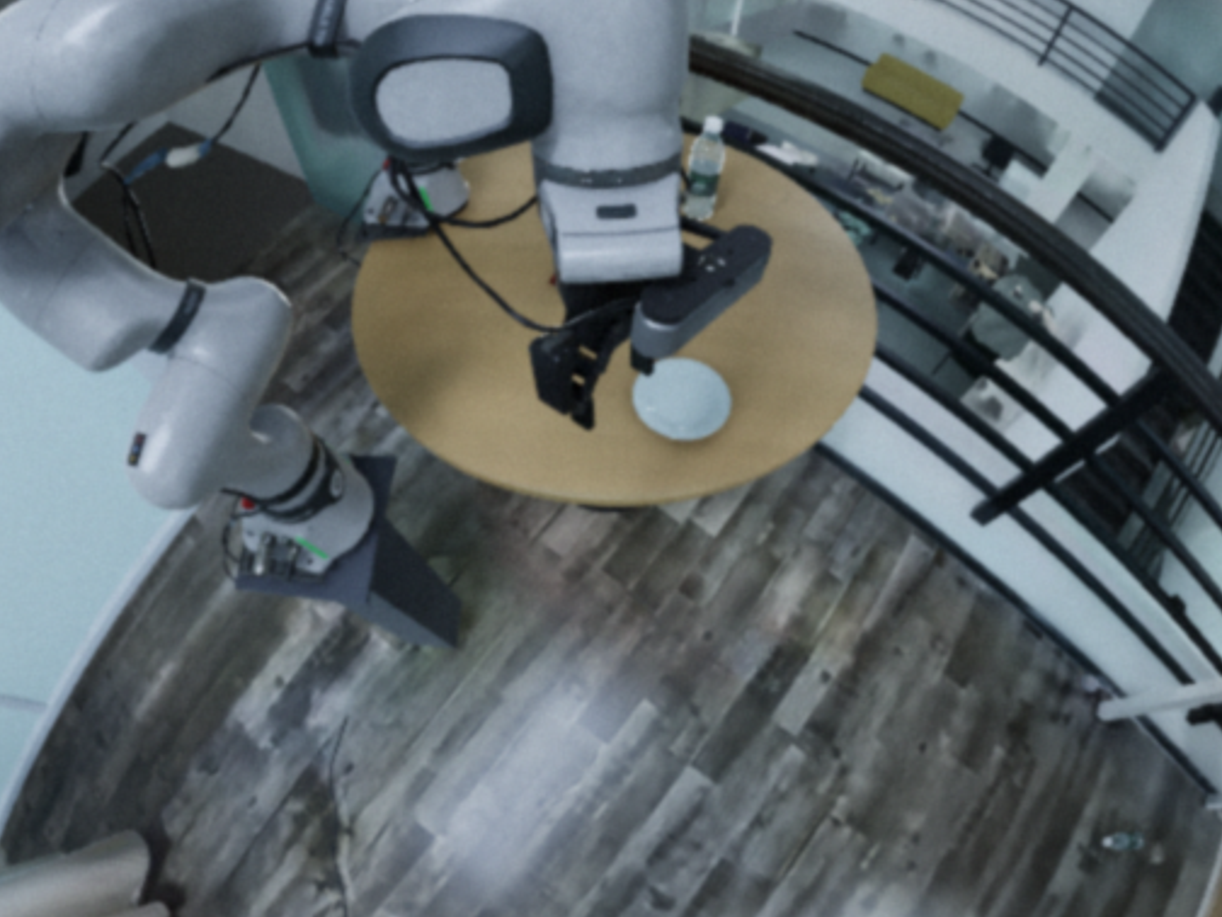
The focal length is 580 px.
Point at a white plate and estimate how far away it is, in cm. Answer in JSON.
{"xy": [687, 386], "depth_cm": 90.9}
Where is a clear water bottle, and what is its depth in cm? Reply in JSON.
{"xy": [701, 166], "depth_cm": 92.1}
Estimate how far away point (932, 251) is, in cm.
107.4
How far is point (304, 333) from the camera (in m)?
1.815
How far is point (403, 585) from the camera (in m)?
1.057
